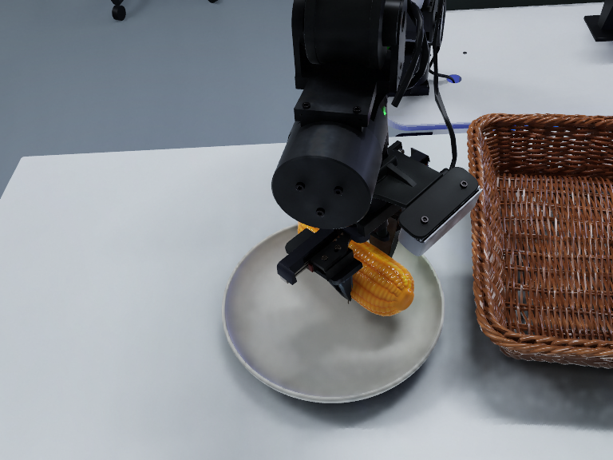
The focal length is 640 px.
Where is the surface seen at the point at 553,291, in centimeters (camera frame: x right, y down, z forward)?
(21.8, 5.5, 56.6)

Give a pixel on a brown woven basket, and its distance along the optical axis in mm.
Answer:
(598, 353), 467 mm

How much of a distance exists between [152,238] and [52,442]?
22.3cm

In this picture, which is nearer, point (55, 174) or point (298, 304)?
point (298, 304)

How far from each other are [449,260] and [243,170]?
0.254 metres

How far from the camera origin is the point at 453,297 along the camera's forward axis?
58.7cm

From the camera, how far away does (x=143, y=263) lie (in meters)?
0.639

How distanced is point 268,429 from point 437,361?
152 mm

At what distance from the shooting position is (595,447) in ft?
1.594

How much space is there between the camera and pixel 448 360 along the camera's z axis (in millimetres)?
544

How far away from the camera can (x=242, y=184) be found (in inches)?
27.84

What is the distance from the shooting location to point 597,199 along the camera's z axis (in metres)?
0.645

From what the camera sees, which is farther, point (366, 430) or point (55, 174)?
point (55, 174)

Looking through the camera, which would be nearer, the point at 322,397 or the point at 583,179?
the point at 322,397

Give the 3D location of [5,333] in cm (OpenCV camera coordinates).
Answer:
(-27.8, 9.5, 59.2)

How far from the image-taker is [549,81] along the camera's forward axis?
822mm

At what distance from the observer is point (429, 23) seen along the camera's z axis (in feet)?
2.333

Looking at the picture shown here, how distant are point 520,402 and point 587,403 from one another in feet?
0.169
